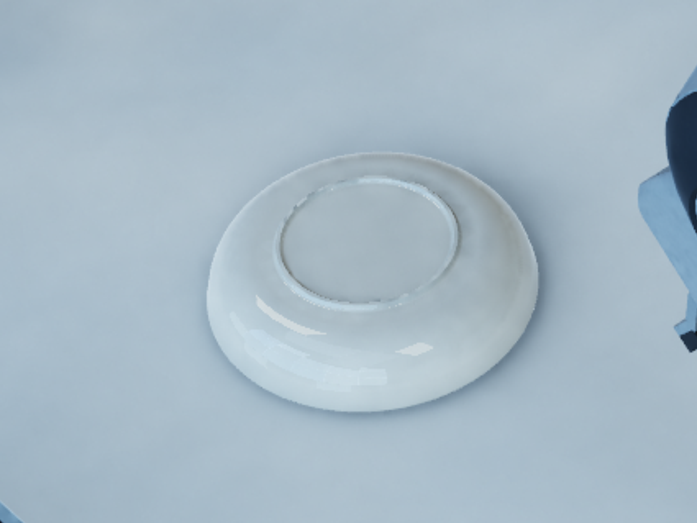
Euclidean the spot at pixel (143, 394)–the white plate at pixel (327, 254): 0.120 meters
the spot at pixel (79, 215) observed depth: 1.083 meters
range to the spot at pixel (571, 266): 1.017 meters
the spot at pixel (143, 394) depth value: 0.983 meters
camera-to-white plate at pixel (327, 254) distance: 0.993 meters
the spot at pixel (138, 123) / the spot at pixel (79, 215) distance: 0.081 meters
